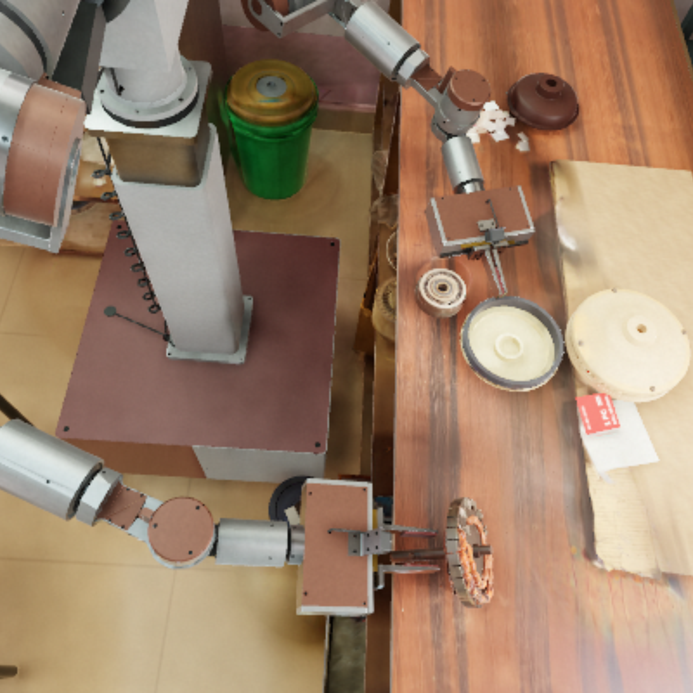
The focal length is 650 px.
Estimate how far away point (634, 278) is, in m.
1.088
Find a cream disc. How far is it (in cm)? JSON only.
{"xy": [645, 333], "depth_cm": 94.8}
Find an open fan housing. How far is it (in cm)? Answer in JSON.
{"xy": [508, 328], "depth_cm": 102.3}
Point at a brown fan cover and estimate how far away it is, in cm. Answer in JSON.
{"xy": [556, 103], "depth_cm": 121.6}
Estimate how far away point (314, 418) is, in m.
1.430
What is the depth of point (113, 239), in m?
1.603
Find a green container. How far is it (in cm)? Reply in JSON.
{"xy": [272, 82], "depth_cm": 181.5}
